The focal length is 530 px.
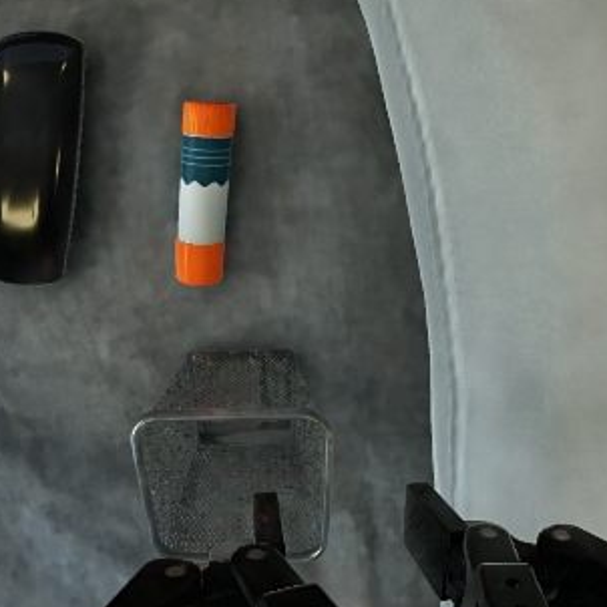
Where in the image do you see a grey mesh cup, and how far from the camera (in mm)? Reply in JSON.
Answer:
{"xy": [242, 413], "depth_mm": 239}

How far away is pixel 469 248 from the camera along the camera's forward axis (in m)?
0.188

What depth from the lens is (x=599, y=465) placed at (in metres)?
0.165

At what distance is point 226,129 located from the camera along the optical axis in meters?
0.273

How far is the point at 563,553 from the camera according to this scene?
0.106m

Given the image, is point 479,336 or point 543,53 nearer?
point 543,53

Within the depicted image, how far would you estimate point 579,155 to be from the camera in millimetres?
146

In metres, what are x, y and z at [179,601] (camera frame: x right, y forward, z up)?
(-0.024, 0.093, -0.060)

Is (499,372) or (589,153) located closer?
(589,153)

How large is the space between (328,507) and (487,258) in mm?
150

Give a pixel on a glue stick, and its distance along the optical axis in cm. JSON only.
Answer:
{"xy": [210, 149], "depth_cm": 27.2}

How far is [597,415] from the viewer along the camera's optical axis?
0.163 m

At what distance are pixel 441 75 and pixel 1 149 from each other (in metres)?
0.236

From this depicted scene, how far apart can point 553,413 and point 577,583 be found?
70 mm

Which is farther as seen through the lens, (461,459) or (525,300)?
(461,459)

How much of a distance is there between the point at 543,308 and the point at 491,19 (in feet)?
0.317

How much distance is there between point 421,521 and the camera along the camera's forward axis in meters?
0.143

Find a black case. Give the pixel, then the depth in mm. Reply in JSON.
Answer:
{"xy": [23, 206], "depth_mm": 281}

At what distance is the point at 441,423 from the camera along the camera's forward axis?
9.00 inches

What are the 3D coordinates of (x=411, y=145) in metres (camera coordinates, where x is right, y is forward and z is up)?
(0.044, 0.211, 0.065)
